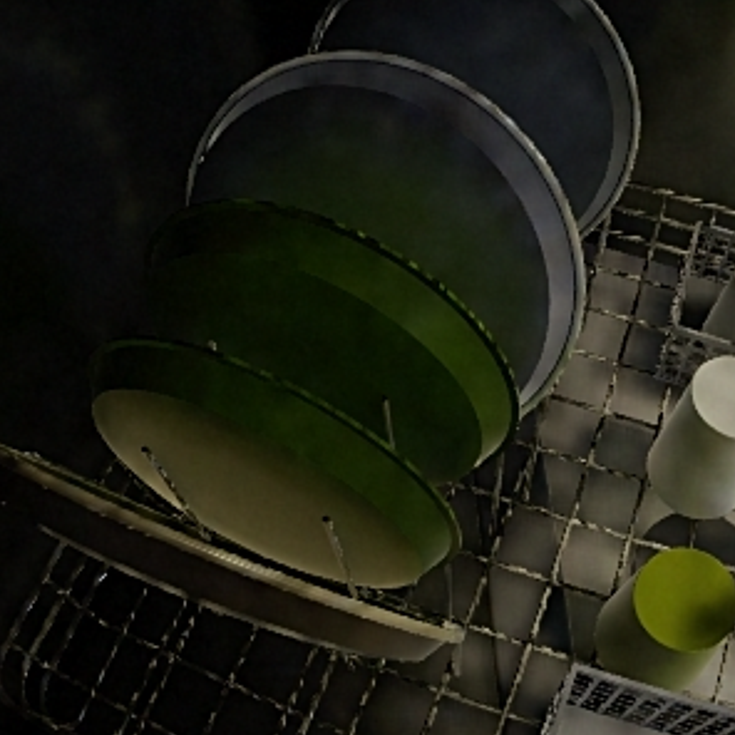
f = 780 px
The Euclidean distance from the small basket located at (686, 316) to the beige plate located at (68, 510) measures 47.7cm.
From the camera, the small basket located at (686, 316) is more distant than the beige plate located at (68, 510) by 33.1cm.
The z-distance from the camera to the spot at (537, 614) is 44.4cm.
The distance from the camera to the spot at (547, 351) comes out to 36.9cm.
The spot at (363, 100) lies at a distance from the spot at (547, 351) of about 14.6cm.
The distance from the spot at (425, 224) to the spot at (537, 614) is 24.3cm.
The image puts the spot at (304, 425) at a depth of 27.6cm.
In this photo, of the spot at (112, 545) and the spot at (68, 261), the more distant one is the spot at (68, 261).
